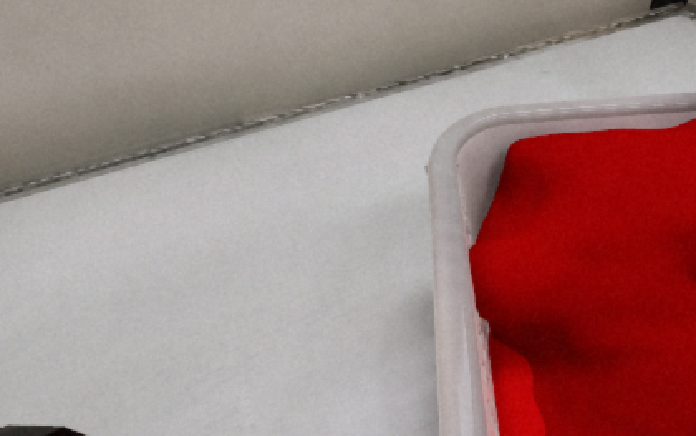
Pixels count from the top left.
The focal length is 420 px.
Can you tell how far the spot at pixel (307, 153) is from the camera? 373mm from the camera.
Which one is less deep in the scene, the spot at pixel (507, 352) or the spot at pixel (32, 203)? Should be the spot at pixel (507, 352).
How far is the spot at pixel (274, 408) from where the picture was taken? Maybe 235mm.
